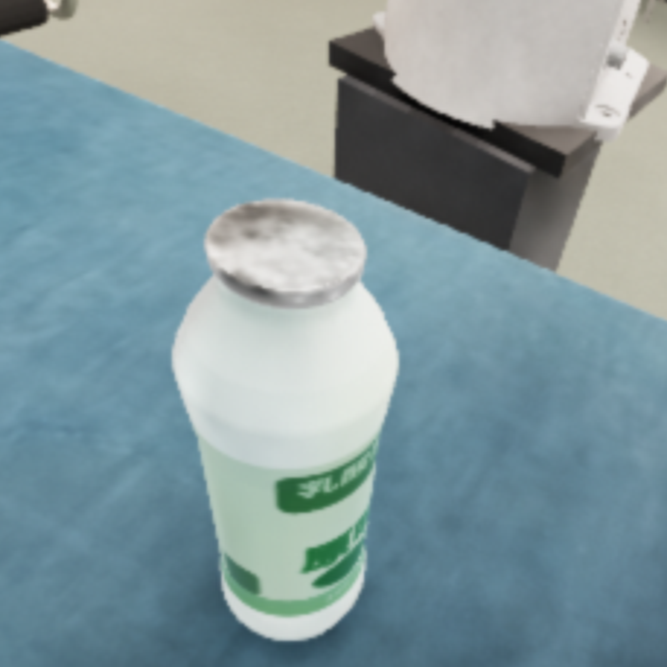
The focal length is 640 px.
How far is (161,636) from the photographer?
17.5 cm

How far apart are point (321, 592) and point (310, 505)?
1.61 inches

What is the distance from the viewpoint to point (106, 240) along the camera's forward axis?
0.298m

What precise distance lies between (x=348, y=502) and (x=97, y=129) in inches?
11.28

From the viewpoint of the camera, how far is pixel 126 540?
0.644 feet

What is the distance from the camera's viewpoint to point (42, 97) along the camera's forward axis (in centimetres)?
37.8

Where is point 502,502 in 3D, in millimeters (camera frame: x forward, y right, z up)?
(206, 57, -58)

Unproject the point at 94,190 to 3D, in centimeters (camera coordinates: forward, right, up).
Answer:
(32.3, -9.6, 5.7)

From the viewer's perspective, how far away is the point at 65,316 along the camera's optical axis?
0.264 m

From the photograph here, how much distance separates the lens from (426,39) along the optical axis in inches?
15.48

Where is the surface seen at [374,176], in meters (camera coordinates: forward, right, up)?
(0.458, 0.034, 0.102)

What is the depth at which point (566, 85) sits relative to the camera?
37.9cm

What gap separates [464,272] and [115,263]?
143 mm

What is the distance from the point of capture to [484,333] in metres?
0.268

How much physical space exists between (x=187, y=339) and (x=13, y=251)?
0.205m

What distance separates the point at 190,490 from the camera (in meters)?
0.209

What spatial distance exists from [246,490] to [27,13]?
112.8 cm
